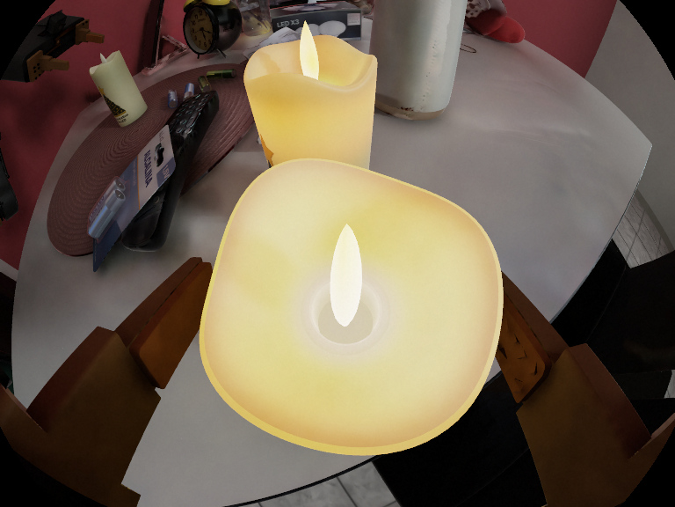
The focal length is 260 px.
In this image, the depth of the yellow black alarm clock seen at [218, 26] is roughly 11.2 inches.
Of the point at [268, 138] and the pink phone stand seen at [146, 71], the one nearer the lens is the point at [268, 138].
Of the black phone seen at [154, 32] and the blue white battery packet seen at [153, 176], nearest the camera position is the blue white battery packet.
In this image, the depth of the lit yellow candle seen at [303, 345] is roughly 1.9 inches.
